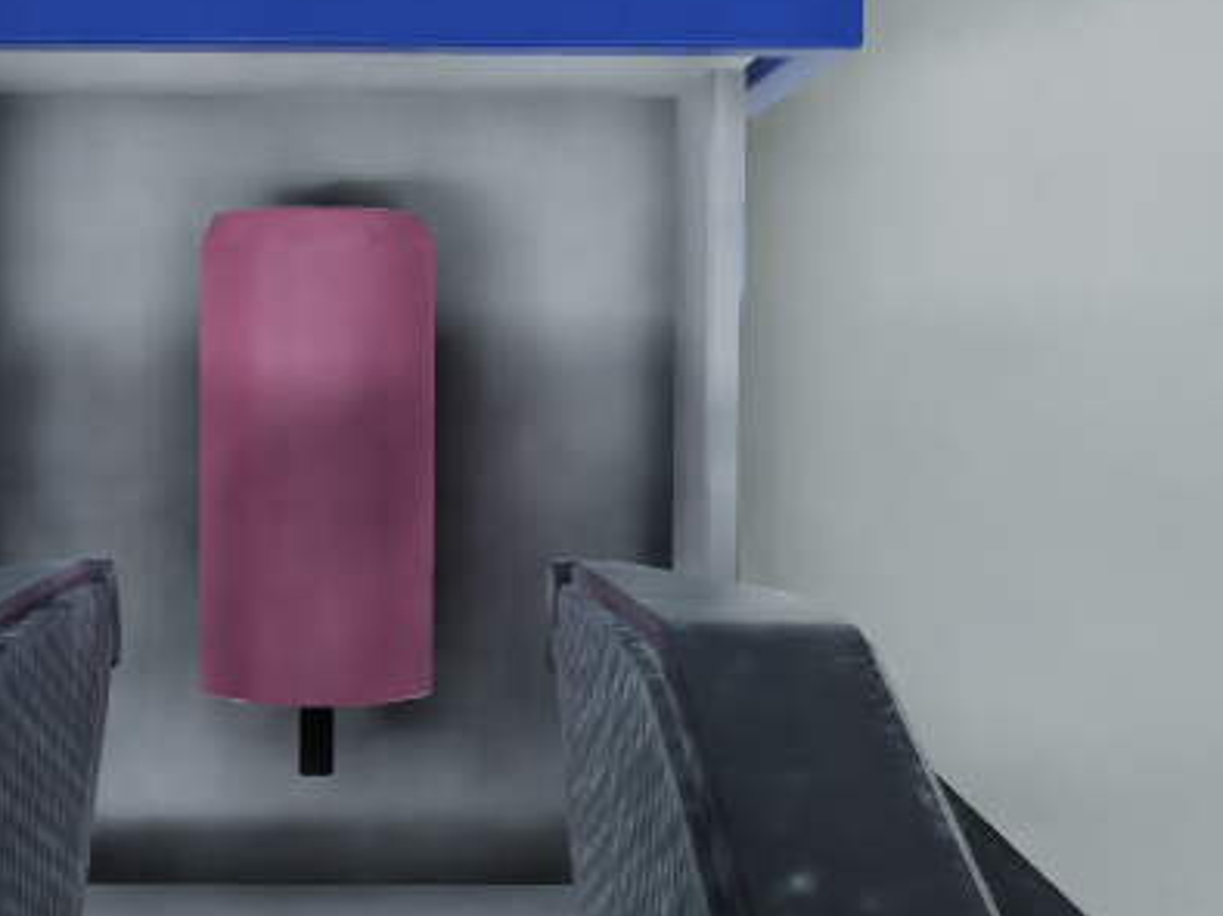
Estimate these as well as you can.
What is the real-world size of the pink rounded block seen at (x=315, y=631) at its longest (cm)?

roughly 3 cm

